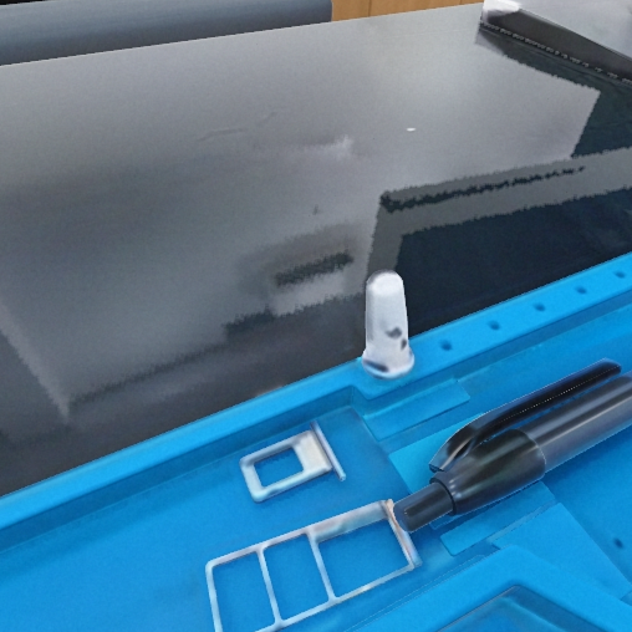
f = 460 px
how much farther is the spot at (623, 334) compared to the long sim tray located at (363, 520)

The spot at (623, 334) is 0.039m farther back.

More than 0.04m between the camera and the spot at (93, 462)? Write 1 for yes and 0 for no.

1

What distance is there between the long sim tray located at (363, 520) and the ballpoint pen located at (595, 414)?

Around 0.052m, point to point.

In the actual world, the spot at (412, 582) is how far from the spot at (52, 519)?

They're about 0.068m apart.

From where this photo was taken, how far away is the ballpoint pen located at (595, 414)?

The camera is 0.095m from the ballpoint pen located at (595, 414).

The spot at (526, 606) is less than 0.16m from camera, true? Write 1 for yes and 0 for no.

1

